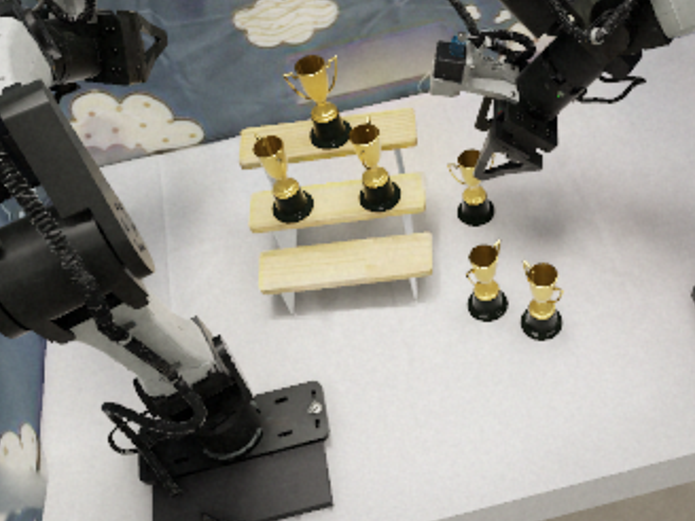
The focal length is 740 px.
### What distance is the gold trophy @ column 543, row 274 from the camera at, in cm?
76.0 cm.

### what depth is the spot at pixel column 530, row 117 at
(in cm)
74.5 cm.

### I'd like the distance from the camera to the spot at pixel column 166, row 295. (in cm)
94.7 cm.

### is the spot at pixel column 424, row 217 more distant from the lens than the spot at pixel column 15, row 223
Yes.

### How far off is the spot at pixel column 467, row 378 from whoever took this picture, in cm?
79.4 cm.

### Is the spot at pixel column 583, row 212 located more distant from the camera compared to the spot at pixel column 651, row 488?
Yes.

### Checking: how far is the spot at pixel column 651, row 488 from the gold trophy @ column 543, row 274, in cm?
26.8 cm.

